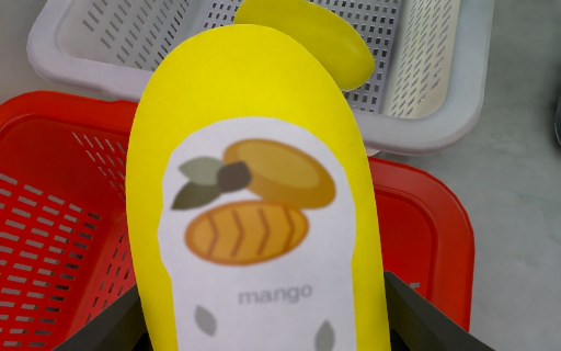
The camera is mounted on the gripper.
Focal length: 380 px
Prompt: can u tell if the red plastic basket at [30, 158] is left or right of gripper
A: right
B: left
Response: B

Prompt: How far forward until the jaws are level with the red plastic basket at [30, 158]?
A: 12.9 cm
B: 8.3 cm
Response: A

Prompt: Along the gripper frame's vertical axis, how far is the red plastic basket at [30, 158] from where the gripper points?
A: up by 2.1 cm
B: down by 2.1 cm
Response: B

